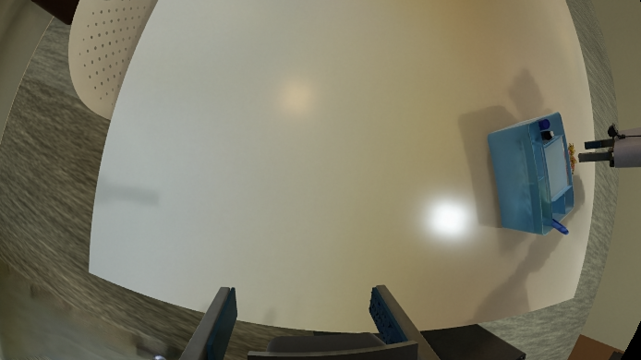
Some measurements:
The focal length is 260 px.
- the chair at (x=80, y=78) forward separation from fingertips along the gripper's axis: 160 mm
- end effector aim correction toward the chair at (x=80, y=78): left: 318 mm, up: 199 mm
- range to the blue desk organizer at (x=538, y=200) from gripper tips: 429 mm
- range to the point at (x=82, y=65) from gripper tips: 421 mm
- fingertip offset to the point at (x=530, y=165): right: 382 mm, up: 69 mm, forward: 171 mm
